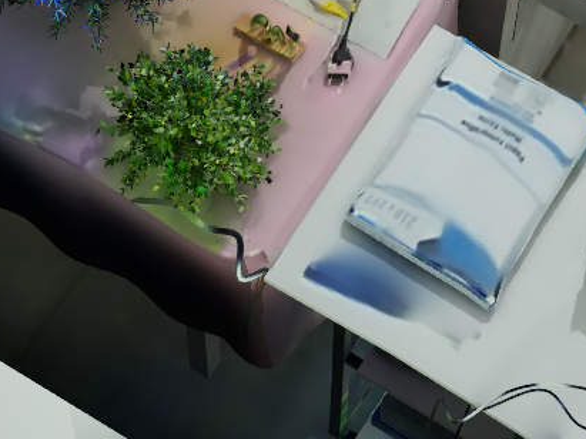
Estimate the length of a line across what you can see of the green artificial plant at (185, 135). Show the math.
True size: about 21.6 cm
Opposite edges: (169, 199), (209, 49)
Size in the image = sqrt((209 - 169)^2 + (199 - 49)^2) = 155 px
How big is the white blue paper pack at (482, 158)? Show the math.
True size: about 31.9 cm
Opposite edges: (416, 263), (532, 81)
Size in the image = sqrt((532 - 416)^2 + (263 - 81)^2) = 216 px
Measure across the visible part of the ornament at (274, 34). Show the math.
True size: about 10.1 cm
Opposite edges: (241, 15), (301, 50)
Size in the image = sqrt((301 - 241)^2 + (50 - 15)^2) = 69 px
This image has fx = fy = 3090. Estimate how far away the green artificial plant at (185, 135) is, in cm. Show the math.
Distance = focal length * true size / size in the image = 3090 * 21.6 / 155 = 430.6 cm
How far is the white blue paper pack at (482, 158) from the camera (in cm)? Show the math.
Distance = focal length * true size / size in the image = 3090 * 31.9 / 216 = 456.3 cm
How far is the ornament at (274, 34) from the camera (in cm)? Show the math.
Distance = focal length * true size / size in the image = 3090 * 10.1 / 69 = 452.3 cm
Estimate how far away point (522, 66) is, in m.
5.048
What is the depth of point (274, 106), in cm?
428.2
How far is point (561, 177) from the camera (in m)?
4.349
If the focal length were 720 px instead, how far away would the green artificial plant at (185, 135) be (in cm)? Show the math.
Distance = focal length * true size / size in the image = 720 * 21.6 / 155 = 100.3 cm
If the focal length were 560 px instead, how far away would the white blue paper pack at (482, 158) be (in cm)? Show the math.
Distance = focal length * true size / size in the image = 560 * 31.9 / 216 = 82.7 cm
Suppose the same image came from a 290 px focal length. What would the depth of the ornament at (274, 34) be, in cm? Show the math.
Distance = focal length * true size / size in the image = 290 * 10.1 / 69 = 42.4 cm
